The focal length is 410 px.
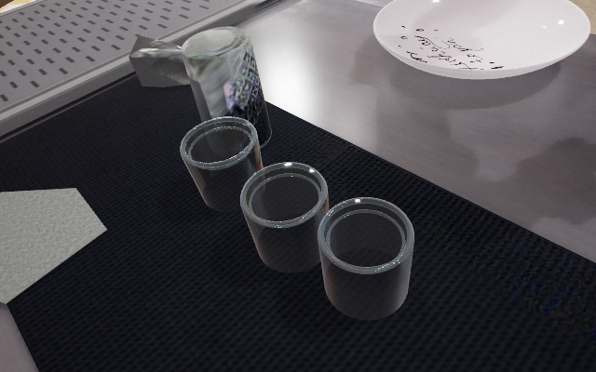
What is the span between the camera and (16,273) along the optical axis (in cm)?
45.1

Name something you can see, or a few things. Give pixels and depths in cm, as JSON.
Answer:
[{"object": "clear glass", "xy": [223, 153], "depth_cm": 43.3}, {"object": "shiny grey block", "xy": [158, 59], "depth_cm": 66.7}, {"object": "tumbler", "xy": [290, 207], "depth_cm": 36.6}]

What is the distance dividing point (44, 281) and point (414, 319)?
1.276 feet

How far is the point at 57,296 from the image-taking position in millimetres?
425

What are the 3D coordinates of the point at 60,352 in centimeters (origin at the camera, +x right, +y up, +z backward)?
(-22.3, -15.6, -37.9)

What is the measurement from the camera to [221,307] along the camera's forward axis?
0.392 metres

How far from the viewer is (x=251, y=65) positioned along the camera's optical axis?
1.598 ft

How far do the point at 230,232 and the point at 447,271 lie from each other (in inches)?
9.14

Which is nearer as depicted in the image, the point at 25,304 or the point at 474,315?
the point at 474,315

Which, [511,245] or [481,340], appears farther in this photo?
[511,245]

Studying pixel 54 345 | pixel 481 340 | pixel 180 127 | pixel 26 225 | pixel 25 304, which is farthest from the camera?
pixel 180 127

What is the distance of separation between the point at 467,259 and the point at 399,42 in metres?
0.426

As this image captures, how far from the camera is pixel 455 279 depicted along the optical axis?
1.254 feet

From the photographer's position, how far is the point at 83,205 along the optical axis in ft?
1.696

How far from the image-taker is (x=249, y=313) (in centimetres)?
38.3

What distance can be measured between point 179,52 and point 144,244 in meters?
0.353

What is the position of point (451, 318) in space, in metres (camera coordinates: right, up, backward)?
(0.135, -0.117, -0.356)

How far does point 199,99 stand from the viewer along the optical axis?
19.75 inches
